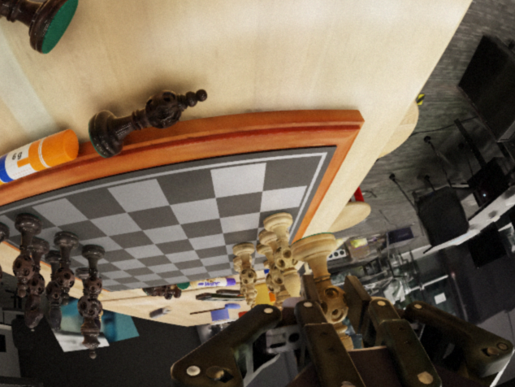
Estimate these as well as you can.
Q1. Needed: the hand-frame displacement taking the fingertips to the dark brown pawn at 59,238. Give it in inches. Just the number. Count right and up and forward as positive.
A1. [-9.4, 0.9, 1.1]

